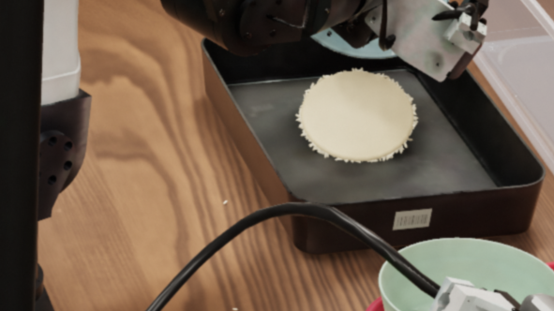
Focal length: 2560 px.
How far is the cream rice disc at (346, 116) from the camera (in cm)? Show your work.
Real size ≈ 8.8 cm
Opposite edges: (298, 121), (415, 110)
Size in the image = √((415 − 298)² + (121 − 110)²) = 118 px
Depth = focal length × real size / size in the image = 2560 × 8.8 / 118 = 190.9 cm
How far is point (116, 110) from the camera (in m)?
1.938
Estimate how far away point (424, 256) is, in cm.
167.7
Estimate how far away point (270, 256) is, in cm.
176.0
